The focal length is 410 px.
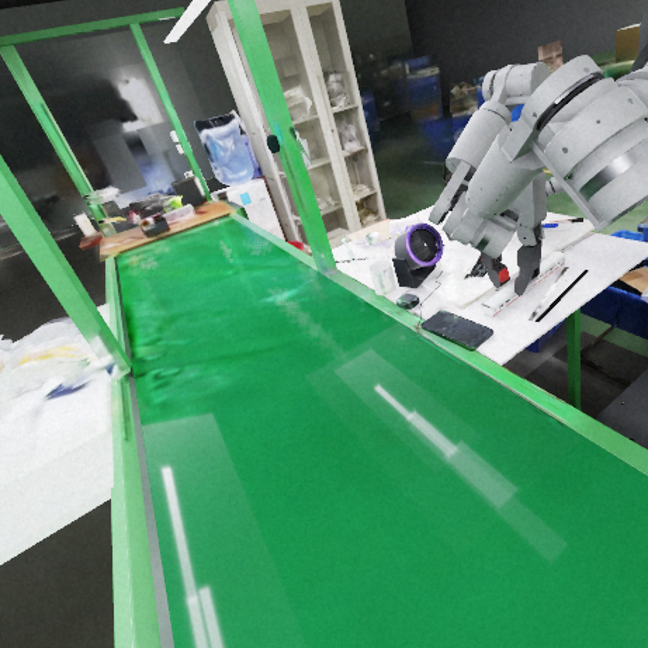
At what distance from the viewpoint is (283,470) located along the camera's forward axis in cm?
78.2

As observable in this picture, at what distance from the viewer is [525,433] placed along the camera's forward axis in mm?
663

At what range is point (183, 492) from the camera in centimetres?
82.2

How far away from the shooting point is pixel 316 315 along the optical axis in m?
1.19

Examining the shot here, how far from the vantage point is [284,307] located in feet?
4.25

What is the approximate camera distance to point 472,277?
106.8 cm

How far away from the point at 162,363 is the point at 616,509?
1.10 m

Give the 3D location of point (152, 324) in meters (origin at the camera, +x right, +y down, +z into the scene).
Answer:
(-0.552, -0.020, 1.484)

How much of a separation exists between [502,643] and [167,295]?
58.79 inches

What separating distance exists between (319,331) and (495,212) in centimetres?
62.9

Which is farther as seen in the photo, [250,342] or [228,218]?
[228,218]

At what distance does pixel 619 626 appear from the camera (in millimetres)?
443

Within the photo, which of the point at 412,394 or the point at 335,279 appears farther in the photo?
the point at 335,279

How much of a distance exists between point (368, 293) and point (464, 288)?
0.954 feet

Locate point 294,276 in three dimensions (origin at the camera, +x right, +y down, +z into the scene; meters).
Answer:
(-0.088, -0.184, 1.468)

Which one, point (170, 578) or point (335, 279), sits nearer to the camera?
point (170, 578)

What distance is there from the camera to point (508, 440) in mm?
665
